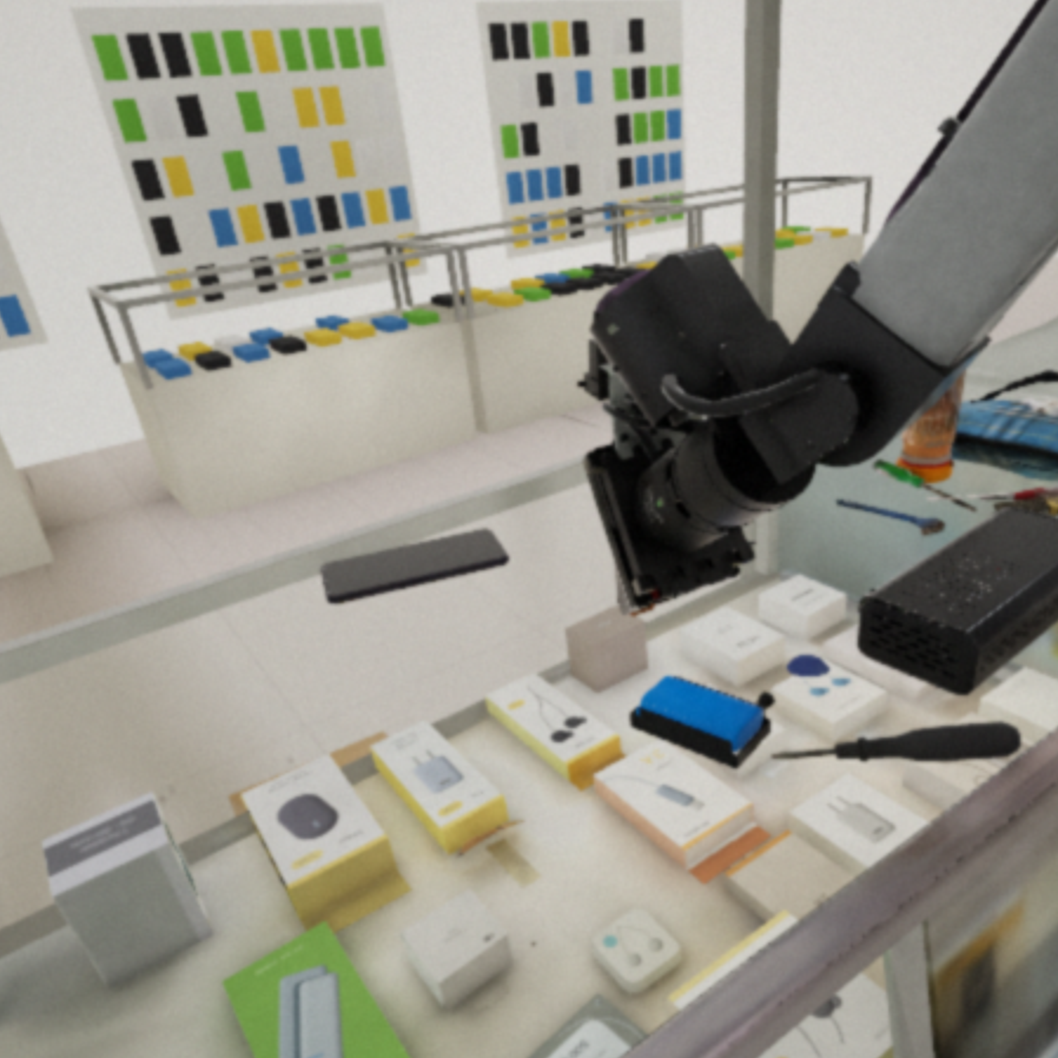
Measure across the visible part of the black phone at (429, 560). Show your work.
Physical size ≈ 16.0 cm
Edges: (323, 585), (501, 545)
Size in pixels = √((501 − 323)² + (585 − 545)²) = 182 px
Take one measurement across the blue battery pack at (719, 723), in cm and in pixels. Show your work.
Physical size ≈ 8.3 cm
Edges: (634, 710), (769, 732)
Size in pixels = √((769 − 634)² + (732 − 710)²) = 137 px
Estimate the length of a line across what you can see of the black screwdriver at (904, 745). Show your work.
Physical size ≈ 13.6 cm
Edges: (770, 755), (1020, 738)
Size in pixels = √((1020 − 770)² + (755 − 738)²) = 251 px
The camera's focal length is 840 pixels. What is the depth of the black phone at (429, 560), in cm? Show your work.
Distance from the camera = focal length × physical size / size in pixels = 840 × 16.0 / 182 = 73.8 cm
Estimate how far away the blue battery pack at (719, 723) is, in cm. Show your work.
Distance from the camera = focal length × physical size / size in pixels = 840 × 8.3 / 137 = 50.9 cm
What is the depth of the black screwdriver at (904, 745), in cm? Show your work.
Distance from the camera = focal length × physical size / size in pixels = 840 × 13.6 / 251 = 45.5 cm
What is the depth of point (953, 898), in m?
0.443
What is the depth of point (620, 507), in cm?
49.3
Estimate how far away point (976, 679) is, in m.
0.524
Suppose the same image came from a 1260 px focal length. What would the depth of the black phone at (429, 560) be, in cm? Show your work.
Distance from the camera = focal length × physical size / size in pixels = 1260 × 16.0 / 182 = 110.8 cm
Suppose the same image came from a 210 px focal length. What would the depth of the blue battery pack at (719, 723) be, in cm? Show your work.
Distance from the camera = focal length × physical size / size in pixels = 210 × 8.3 / 137 = 12.7 cm
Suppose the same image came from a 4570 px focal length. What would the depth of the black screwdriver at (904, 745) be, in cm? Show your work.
Distance from the camera = focal length × physical size / size in pixels = 4570 × 13.6 / 251 = 247.6 cm
